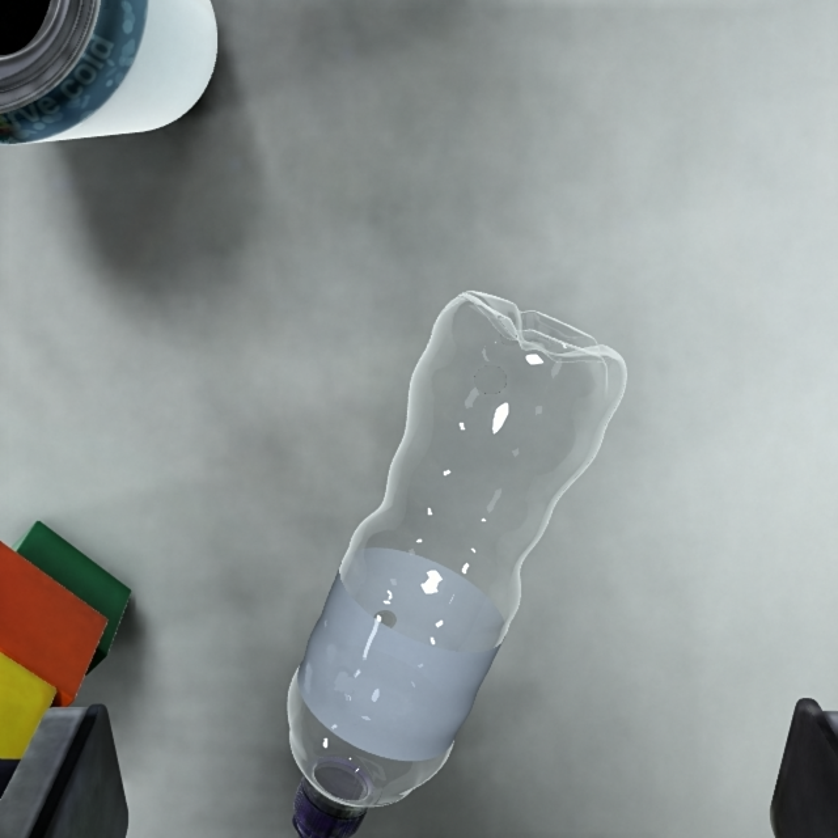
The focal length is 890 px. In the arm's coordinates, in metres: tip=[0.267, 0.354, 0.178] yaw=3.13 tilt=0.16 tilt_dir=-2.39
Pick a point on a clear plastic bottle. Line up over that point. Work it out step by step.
Clear plastic bottle: pixel (487, 422)
Where the gripper would land: (358, 316)
Offset right in the picture ≈ 0.039 m
Offset up in the picture ≈ -0.022 m
Picture right, in the arm's axes = (cos(yaw), sin(yaw)) = (cos(3.13), sin(3.13)) = (-1.000, 0.012)
Picture up, in the arm's axes = (-sin(yaw), cos(yaw)) = (-0.012, -1.000)
Move = offset right · picture right + offset up · picture up = 0.039 · (-1.000, 0.012) + (-0.022) · (-0.012, -1.000) = (-0.039, 0.022) m
Target = tip + move = (0.267, 0.354) + (-0.039, 0.022) = (0.228, 0.376) m
Length of the move = √((-0.039)² + 0.022²) = 0.045 m
Already lined up (within 0.02 m)? 0.045 ≥ 0.02, so no
